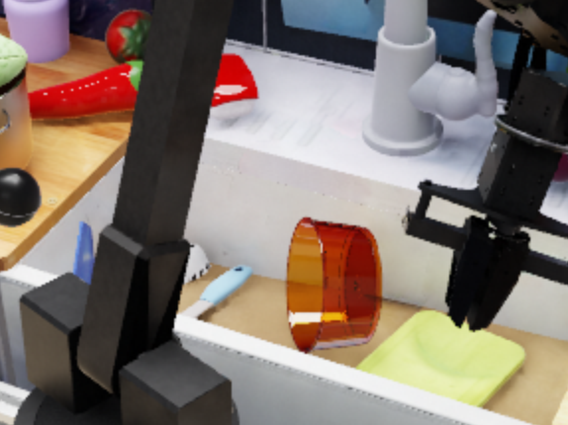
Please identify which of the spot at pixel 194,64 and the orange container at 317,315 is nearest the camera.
Looking at the spot at pixel 194,64 and the orange container at 317,315, the camera sits closer to the spot at pixel 194,64.

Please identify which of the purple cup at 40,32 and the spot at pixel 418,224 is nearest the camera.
Looking at the purple cup at 40,32 and the spot at pixel 418,224, the camera sits closer to the spot at pixel 418,224.

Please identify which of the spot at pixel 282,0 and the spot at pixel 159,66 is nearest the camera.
Looking at the spot at pixel 282,0 and the spot at pixel 159,66, the camera sits closer to the spot at pixel 159,66.

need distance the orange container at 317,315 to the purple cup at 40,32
Measured in 3D, the distance from the orange container at 317,315 to the purple cup at 40,32 is 29.2 cm.

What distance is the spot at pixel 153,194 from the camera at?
The range from the camera to the spot at pixel 153,194 is 51.8 cm.

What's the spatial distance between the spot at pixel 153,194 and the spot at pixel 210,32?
Going straight from the spot at pixel 153,194 to the spot at pixel 210,32 covers 6.5 cm.

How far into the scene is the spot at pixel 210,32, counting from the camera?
The spot at pixel 210,32 appears at a camera distance of 50.5 cm.

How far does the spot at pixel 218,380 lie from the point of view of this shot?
From the viewpoint of this photo, the spot at pixel 218,380 is 52.8 cm away.

